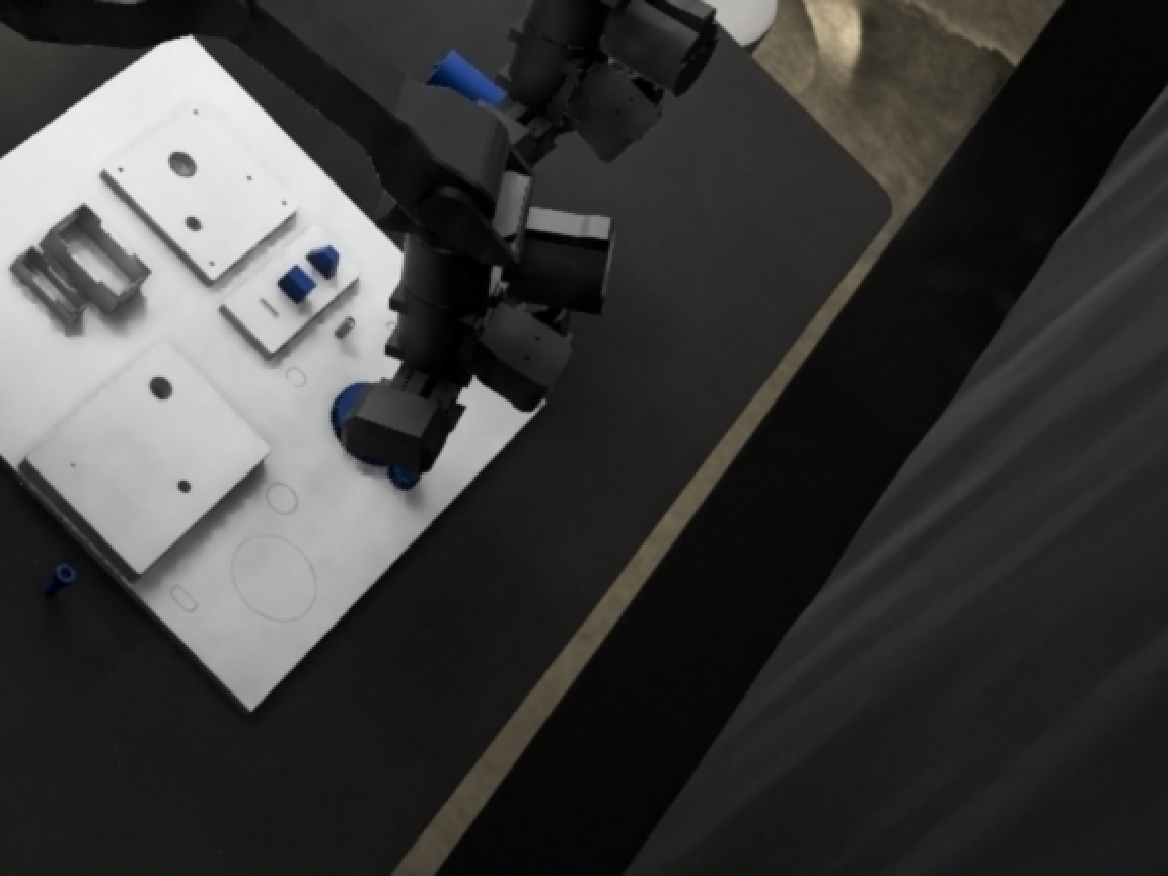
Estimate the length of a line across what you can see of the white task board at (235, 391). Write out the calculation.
True size ≈ 38.3 cm
Edges: (5, 156), (397, 557)
Apparent size = sqrt((397 - 5)^2 + (557 - 156)^2) = 561 px
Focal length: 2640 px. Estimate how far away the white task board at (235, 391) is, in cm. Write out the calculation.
Distance = focal length * true size / apparent size = 2640 * 38.3 / 561 = 180.2 cm
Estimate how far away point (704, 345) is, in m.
2.071
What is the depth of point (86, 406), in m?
1.723
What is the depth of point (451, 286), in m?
1.650
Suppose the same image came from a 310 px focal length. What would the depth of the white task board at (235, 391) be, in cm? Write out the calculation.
Distance = focal length * true size / apparent size = 310 * 38.3 / 561 = 21.2 cm
